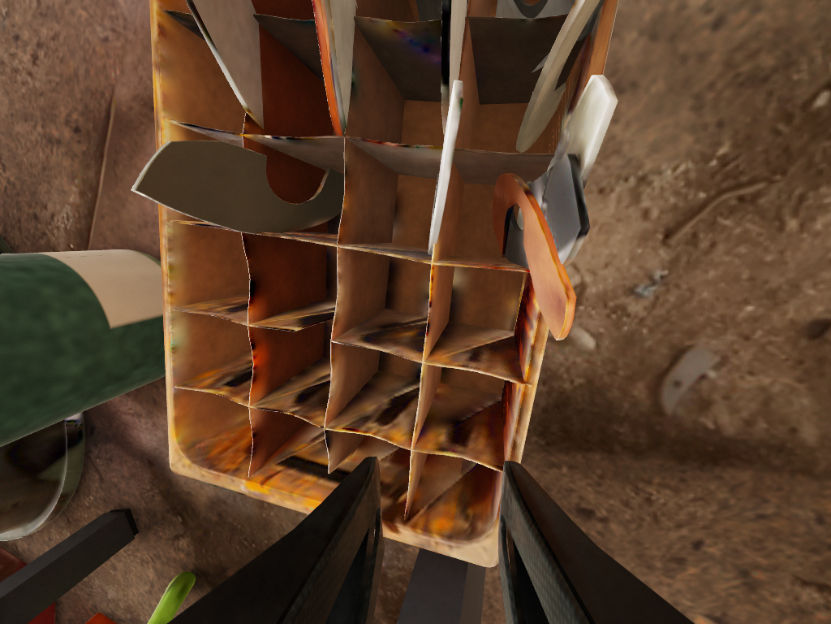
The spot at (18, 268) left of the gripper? yes
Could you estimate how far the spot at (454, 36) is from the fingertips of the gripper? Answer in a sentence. The spot at (454, 36) is located 16.3 cm from the end effector's fingertips.
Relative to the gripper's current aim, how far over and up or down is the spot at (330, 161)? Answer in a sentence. The in-plane displacement between the gripper axis and the spot at (330, 161) amounts to 8.0 cm to the left and 9.1 cm up.
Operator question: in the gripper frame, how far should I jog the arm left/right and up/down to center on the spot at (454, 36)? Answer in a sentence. Aligning the claw with the spot at (454, 36) in the gripper frame takes 0.3 cm to the right and 13.0 cm up.
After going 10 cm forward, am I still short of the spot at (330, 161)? yes
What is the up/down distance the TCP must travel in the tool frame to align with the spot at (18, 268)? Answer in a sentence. The gripper's vertical error to the spot at (18, 268), expressed in its own frame, is 1.2 cm up.
